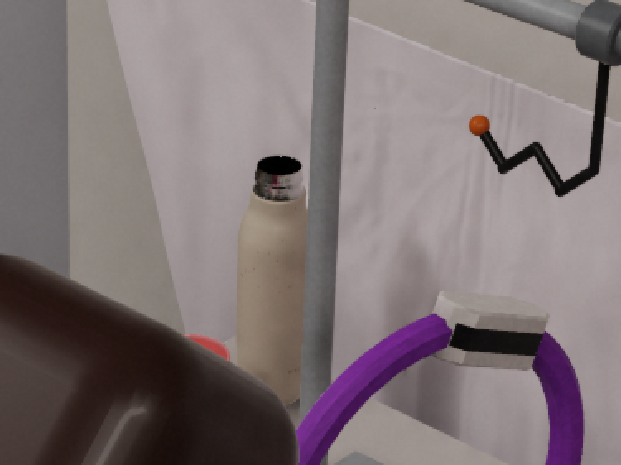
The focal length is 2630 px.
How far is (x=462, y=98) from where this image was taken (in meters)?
2.167

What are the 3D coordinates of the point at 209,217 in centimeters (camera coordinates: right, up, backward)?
(-9.4, 1.4, -243.6)

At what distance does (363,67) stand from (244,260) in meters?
0.194

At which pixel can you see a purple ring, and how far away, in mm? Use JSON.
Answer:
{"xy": [509, 335], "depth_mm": 1695}

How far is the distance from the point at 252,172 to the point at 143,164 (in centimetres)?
45.9

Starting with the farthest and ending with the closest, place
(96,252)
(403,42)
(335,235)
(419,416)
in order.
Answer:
(96,252) > (419,416) > (403,42) > (335,235)

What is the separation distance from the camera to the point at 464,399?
7.557ft

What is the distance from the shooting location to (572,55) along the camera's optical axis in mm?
2374

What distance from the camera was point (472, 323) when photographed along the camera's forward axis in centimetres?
167.0

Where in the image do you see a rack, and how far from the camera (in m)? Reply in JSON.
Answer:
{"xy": [620, 30], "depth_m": 1.736}

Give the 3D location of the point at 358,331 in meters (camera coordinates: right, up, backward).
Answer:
(0.043, -0.089, -2.360)

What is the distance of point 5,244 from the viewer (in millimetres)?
3080

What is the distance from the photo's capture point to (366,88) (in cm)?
223.7

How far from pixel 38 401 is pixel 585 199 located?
3.716ft

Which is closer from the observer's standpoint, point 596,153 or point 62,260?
point 596,153

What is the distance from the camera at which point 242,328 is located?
2.236 meters

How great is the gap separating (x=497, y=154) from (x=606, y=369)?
0.383m

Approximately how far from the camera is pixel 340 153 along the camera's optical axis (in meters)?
1.960

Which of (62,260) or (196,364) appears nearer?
(196,364)
